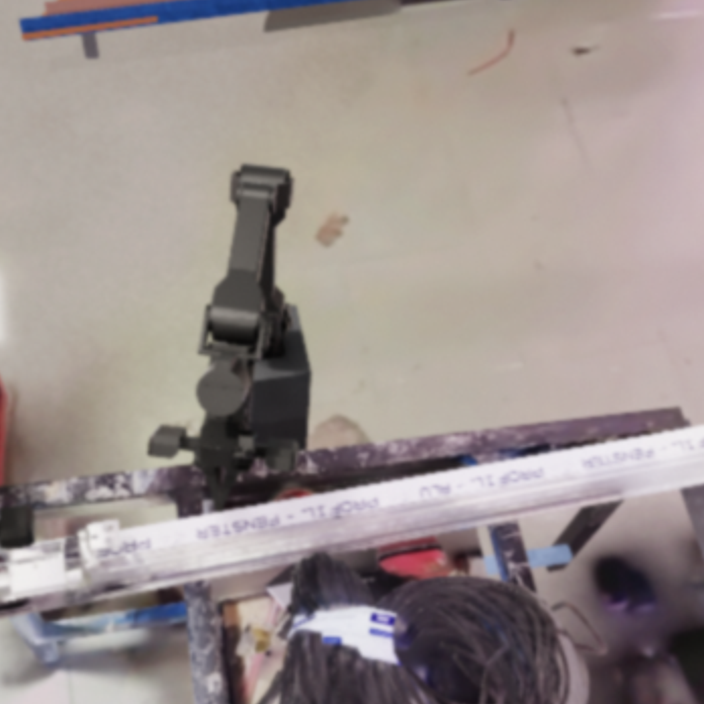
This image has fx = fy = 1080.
Query: What distance is the spot at pixel (x=231, y=344) from the camera at in feet?
Result: The picture puts the spot at pixel (x=231, y=344) at a depth of 4.4 feet.
Query: Are the camera and the spot at pixel (x=450, y=514) less than 4 feet apart? Write 1 for yes and 0 for no.
Result: 0
Query: depth of the spot at pixel (x=237, y=292)
Use feet.
Result: The estimated depth of the spot at pixel (x=237, y=292) from the camera is 4.4 feet.
